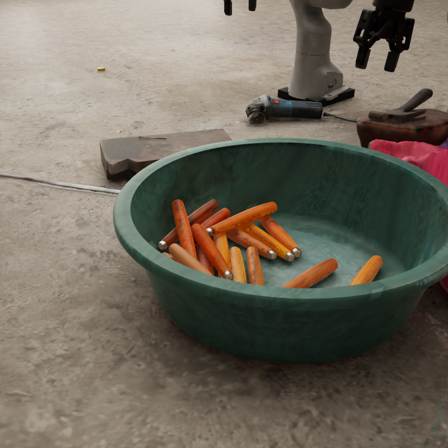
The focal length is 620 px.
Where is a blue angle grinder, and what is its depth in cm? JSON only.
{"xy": [273, 109], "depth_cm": 191.6}
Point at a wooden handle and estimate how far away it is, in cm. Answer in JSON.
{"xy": [368, 268], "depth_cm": 116.0}
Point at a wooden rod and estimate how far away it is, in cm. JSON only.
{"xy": [209, 207], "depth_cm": 129.6}
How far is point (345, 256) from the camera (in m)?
1.25
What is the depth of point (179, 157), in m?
1.27
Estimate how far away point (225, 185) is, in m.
1.35
